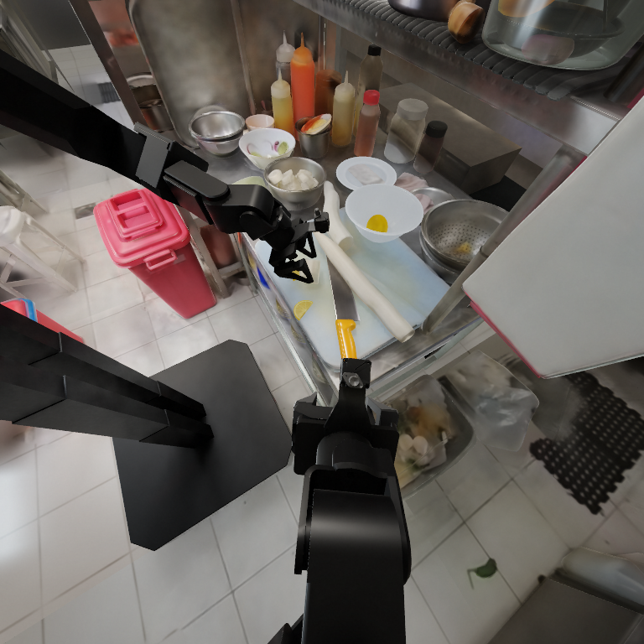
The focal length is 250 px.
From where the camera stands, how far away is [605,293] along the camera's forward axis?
204 mm

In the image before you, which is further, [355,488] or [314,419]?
[314,419]

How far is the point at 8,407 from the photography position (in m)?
0.363

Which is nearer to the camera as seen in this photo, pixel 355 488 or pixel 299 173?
pixel 355 488

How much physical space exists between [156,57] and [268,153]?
36.4 cm

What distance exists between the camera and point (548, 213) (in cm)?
21.9

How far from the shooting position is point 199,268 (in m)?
1.296

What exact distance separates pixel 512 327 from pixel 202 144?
3.216 feet

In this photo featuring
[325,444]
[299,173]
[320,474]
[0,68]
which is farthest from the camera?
[299,173]

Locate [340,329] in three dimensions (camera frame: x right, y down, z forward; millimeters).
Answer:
(38, 14, 513)

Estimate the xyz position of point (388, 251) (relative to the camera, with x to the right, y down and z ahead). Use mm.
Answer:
(171, -179, 651)

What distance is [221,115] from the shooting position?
85.3 cm

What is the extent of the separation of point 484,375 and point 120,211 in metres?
1.567

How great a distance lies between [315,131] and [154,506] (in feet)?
4.518

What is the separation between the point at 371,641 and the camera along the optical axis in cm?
13.9

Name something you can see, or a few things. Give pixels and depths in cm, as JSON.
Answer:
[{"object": "pink bin", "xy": [191, 299], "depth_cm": 142.1}, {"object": "long white radish", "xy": [392, 314], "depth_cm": 51.3}]

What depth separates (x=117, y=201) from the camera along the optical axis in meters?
1.139

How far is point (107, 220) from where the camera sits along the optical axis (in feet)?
3.634
